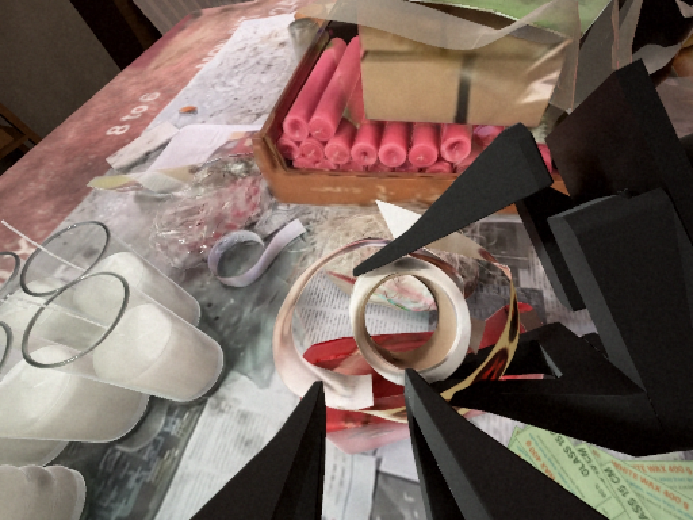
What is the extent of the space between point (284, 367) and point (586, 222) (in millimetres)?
123

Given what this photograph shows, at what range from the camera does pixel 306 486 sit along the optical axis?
87mm

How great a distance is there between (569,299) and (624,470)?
0.23 meters

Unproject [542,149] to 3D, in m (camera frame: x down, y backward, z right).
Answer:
(-0.129, -0.359, 0.228)

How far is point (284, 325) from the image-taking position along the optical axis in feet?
0.49

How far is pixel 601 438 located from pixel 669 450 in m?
0.01

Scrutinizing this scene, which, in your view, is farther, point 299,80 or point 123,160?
point 123,160

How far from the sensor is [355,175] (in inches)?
15.76

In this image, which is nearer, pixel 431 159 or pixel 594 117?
pixel 594 117

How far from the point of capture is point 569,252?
0.10 meters

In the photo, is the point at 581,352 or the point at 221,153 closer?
the point at 581,352

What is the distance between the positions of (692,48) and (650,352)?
1.955 ft

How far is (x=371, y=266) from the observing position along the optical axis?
125 mm

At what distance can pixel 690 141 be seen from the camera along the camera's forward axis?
0.09 m

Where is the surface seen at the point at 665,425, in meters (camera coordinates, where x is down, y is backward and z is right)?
(0.044, -0.082, 0.085)

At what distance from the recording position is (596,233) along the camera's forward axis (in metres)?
0.08

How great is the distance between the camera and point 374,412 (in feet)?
0.41
